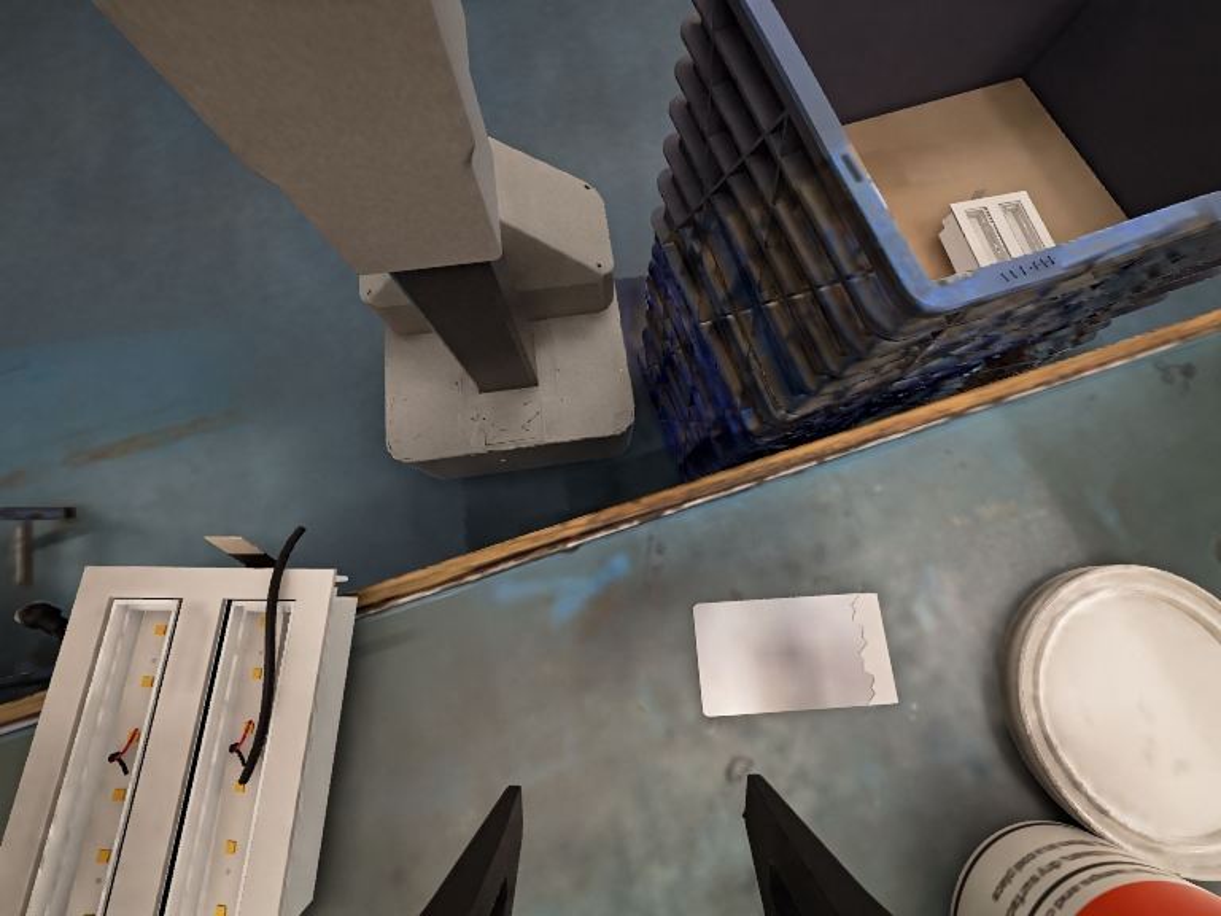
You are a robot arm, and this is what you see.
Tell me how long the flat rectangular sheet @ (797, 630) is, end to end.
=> Approximately 93 mm
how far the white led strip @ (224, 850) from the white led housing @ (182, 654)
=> Approximately 75 mm
